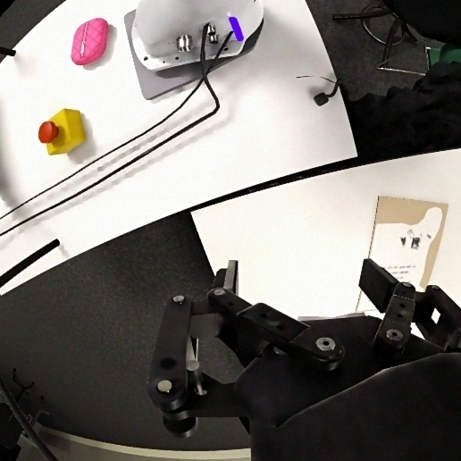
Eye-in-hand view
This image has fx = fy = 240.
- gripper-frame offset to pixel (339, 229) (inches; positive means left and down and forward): -6, 2, 11
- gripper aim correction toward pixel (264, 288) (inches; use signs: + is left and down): 0, 7
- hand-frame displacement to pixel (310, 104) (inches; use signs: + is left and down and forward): -3, -7, 10
